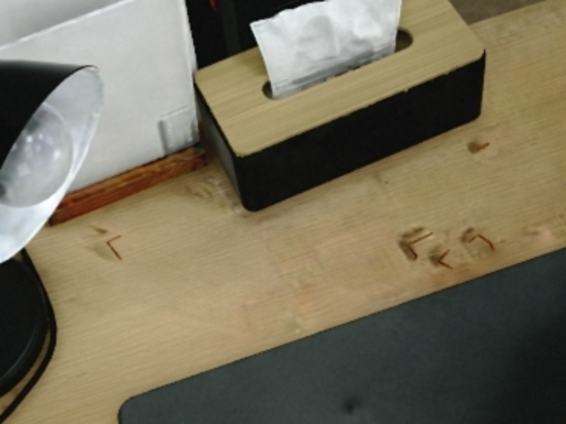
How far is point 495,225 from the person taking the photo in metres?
1.104

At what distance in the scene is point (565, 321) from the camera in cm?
104.8

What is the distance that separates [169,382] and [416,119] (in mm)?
304

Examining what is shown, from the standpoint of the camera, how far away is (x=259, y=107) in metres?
1.084

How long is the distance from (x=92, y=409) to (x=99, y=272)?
125mm

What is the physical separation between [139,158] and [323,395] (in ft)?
0.863

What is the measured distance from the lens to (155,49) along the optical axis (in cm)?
101.6

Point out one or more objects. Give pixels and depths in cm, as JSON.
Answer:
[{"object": "tissue box", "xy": [441, 31], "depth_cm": 111.5}]

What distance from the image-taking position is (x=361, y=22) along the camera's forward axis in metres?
1.097

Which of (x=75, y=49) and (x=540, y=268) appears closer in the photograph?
(x=75, y=49)

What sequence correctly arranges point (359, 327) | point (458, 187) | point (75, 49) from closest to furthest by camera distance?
point (75, 49)
point (359, 327)
point (458, 187)

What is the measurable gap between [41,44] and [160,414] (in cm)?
30.1

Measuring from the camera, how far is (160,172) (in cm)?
113.5

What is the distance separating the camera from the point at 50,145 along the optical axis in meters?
0.696

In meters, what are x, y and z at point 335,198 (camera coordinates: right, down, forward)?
(0.045, -0.012, 1.130)

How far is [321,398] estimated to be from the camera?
1.025 m

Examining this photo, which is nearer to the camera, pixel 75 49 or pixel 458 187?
pixel 75 49

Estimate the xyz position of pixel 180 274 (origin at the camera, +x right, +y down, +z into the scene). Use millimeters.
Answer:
(-86, 52, 1099)
